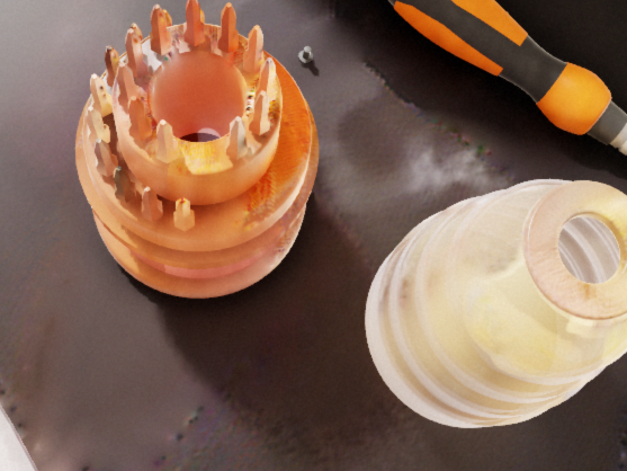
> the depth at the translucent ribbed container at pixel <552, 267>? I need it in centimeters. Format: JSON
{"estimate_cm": 14.7}
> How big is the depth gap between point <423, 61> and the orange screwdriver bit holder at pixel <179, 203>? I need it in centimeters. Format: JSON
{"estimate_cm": 8.2}
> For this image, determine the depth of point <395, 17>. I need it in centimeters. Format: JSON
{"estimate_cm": 24.7}
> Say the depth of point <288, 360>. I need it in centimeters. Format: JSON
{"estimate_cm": 22.1}
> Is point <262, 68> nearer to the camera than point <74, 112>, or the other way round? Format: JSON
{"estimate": "point <262, 68>"}
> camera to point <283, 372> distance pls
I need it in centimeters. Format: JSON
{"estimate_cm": 22.1}
